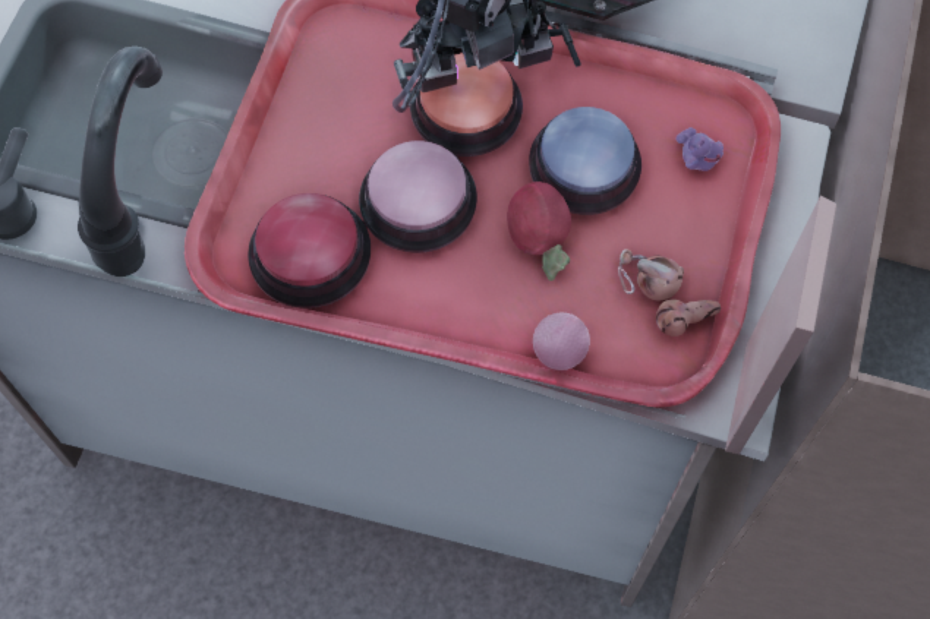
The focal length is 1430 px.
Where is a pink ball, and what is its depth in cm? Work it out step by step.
Position in the image: (554, 340)
Edges: (533, 341), (590, 341)
Apparent size = 590 − 533 = 57 px
True size ≈ 4.1 cm
Depth = focal length × true size / apparent size = 1430 × 4.1 / 57 = 102.9 cm
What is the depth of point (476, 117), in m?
1.113
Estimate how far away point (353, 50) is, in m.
1.170
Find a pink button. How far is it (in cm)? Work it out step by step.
Position in the image: (409, 211)
Edges: (377, 238), (458, 158)
Apparent size = √((458 − 377)² + (238 − 158)²) = 114 px
True size ≈ 8.6 cm
Depth = focal length × true size / apparent size = 1430 × 8.6 / 114 = 107.9 cm
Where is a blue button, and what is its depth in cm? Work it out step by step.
Position in the image: (586, 154)
Edges: (546, 124), (630, 195)
Apparent size = √((630 − 546)² + (195 − 124)²) = 110 px
True size ≈ 8.7 cm
Depth = focal length × true size / apparent size = 1430 × 8.7 / 110 = 113.1 cm
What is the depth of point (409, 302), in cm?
107.4
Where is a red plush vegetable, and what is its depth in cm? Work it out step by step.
Position in the image: (551, 220)
Edges: (520, 250), (567, 205)
Apparent size = √((567 − 520)² + (250 − 205)²) = 65 px
True size ≈ 4.9 cm
Depth = focal length × true size / apparent size = 1430 × 4.9 / 65 = 107.8 cm
